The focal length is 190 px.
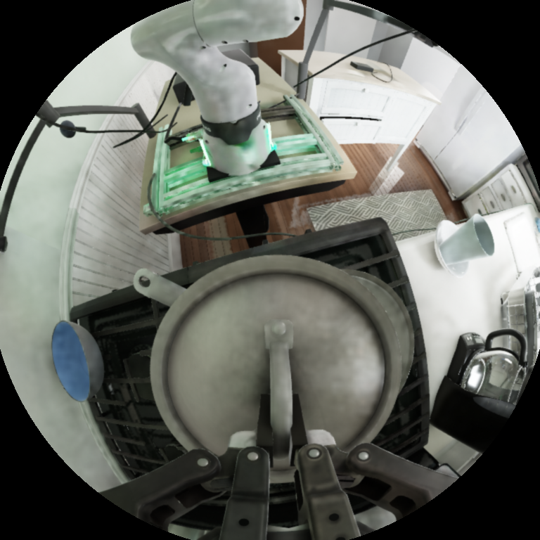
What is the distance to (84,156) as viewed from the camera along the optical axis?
15.72 inches

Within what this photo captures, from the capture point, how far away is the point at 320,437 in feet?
0.197

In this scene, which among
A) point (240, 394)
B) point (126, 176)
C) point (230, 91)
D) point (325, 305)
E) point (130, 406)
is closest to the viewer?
point (240, 394)

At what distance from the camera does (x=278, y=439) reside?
6.3 centimetres

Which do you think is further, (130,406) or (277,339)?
(130,406)

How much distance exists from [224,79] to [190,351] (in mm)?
346

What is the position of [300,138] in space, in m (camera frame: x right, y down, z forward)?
(0.083, -0.354, 0.436)

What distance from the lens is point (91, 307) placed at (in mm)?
288

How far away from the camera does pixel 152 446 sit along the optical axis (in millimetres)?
275

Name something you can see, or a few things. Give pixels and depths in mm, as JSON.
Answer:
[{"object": "small round bowl", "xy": [69, 356], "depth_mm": 244}, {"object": "grey-green cup", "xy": [468, 245], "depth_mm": 229}, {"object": "stove grate", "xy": [317, 243], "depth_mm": 306}]

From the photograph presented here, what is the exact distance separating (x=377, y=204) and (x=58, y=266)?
1884mm

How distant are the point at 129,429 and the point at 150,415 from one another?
9.3 cm

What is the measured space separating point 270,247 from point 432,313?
0.367 m

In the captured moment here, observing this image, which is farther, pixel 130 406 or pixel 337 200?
pixel 337 200

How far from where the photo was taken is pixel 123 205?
2.281ft

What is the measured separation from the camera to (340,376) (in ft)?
0.359

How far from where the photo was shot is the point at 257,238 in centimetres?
84.7

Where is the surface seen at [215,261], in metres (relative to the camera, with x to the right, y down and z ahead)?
(-0.089, -0.014, 0.308)
